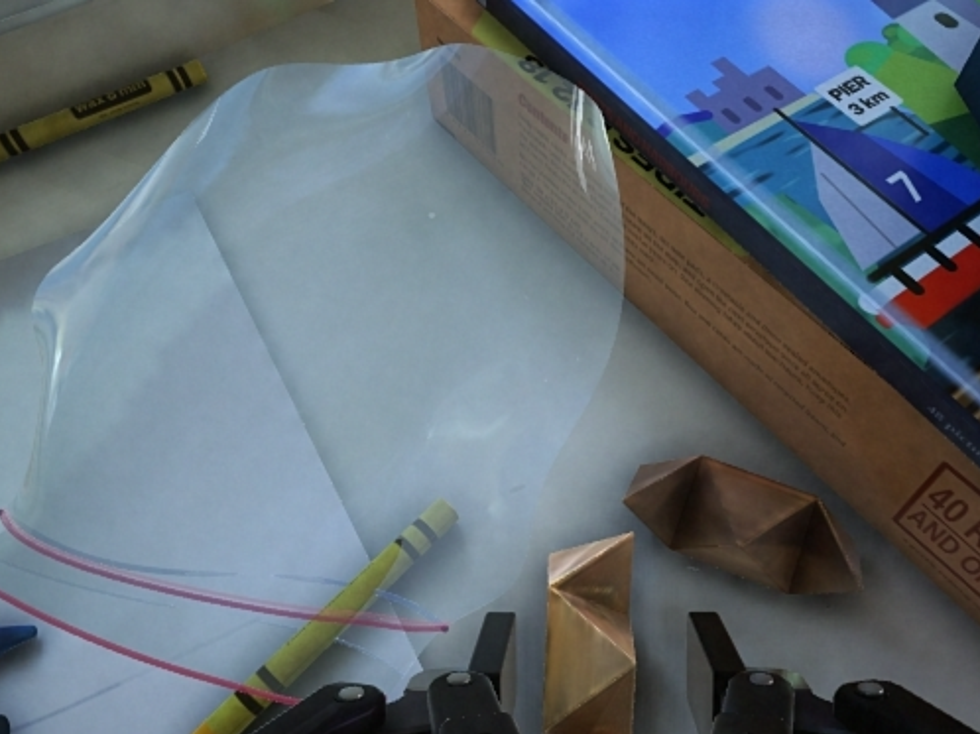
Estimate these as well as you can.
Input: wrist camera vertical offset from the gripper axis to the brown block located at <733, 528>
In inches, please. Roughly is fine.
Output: 1 up
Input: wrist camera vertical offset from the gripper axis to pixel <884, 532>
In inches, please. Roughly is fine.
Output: 1 up
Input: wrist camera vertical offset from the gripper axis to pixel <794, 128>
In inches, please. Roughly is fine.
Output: 5 up
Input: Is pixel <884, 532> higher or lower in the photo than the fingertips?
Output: higher
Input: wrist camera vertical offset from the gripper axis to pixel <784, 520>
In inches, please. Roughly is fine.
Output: 1 up
